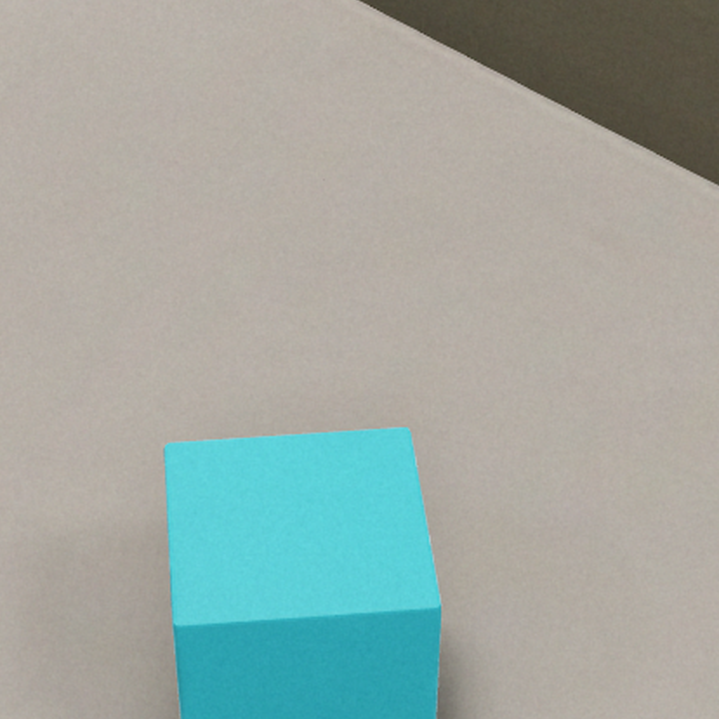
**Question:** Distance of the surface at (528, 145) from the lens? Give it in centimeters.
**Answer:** 45.5 cm

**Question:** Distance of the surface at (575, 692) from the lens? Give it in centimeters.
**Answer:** 33.6 cm

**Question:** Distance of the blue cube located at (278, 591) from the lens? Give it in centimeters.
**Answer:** 29.8 cm

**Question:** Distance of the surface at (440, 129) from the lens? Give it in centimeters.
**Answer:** 45.9 cm

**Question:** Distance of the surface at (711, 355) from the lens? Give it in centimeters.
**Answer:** 40.1 cm

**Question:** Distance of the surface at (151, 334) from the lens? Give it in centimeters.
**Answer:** 40.5 cm

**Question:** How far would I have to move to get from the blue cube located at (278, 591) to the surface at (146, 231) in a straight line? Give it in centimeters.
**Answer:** 15.0 cm

